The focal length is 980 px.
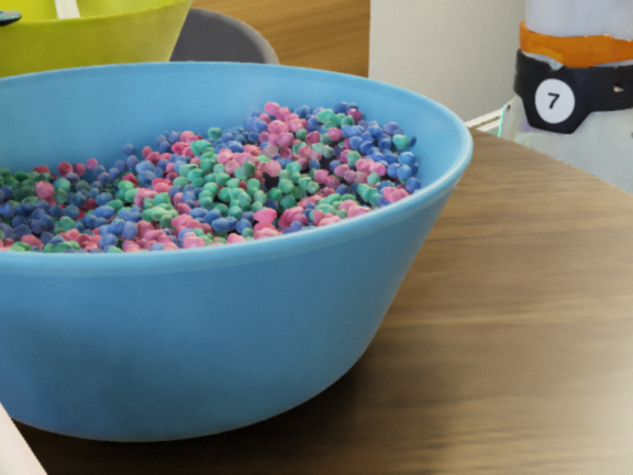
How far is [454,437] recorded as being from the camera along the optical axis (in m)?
0.252

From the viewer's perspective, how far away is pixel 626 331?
0.303 metres

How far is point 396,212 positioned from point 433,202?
0.059 ft

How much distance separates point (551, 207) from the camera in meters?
0.403

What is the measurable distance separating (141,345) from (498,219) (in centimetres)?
21.3

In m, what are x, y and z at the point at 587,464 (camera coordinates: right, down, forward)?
(0.067, 0.056, 0.240)

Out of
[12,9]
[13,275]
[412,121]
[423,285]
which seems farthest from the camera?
[12,9]

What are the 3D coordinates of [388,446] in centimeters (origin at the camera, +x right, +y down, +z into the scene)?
(1.8, 5.3, 24.8)

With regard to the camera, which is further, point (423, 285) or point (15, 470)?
point (423, 285)

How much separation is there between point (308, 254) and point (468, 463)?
2.96 inches

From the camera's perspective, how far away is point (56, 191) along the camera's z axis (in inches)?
12.19

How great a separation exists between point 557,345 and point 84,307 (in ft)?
0.507

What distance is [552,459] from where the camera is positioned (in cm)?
24.3

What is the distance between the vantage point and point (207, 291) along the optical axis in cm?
20.2

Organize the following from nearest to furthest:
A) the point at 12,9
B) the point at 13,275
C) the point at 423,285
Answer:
the point at 13,275, the point at 423,285, the point at 12,9

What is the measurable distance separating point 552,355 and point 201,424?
0.112 m

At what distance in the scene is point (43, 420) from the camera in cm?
23.8

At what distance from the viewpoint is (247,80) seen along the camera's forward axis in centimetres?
34.7

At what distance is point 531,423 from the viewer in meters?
0.257

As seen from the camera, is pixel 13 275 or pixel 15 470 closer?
pixel 15 470

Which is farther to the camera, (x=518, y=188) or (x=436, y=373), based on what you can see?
(x=518, y=188)

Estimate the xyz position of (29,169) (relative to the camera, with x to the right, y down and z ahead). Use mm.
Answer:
(-96, -23, 329)
